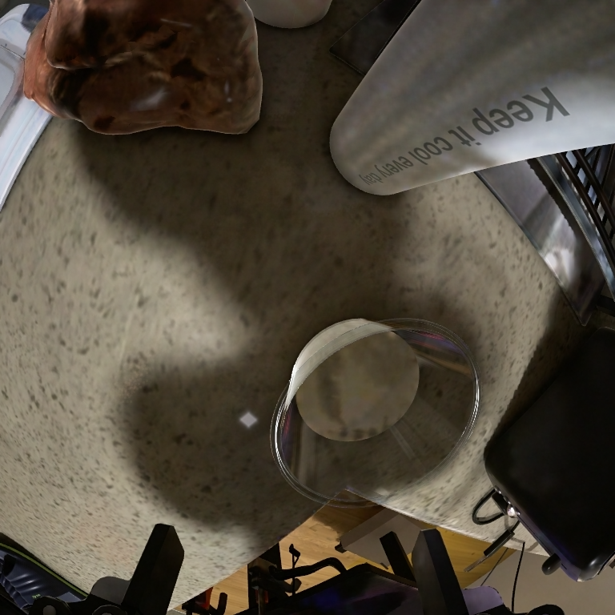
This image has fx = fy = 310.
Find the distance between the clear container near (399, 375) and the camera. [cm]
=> 22.0 centimetres.
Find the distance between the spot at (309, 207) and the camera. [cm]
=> 20.3 centimetres.
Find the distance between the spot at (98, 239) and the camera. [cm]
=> 18.5 centimetres.
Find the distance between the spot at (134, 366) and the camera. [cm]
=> 20.9 centimetres.
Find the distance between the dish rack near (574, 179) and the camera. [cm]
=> 14.0 centimetres.
